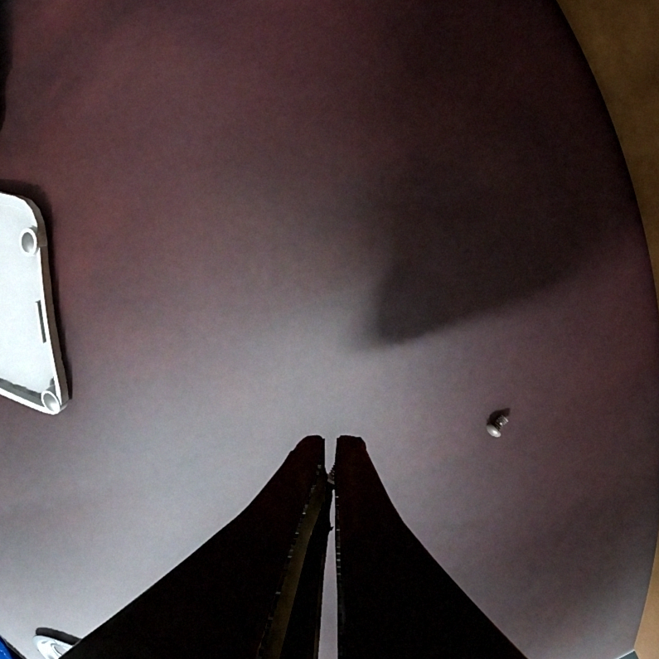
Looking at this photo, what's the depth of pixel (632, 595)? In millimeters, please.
144 mm.
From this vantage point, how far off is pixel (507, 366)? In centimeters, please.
10.4 cm.
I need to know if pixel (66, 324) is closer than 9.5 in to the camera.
Yes.
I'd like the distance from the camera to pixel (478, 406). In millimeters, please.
108 mm.
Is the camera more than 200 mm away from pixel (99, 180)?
No.
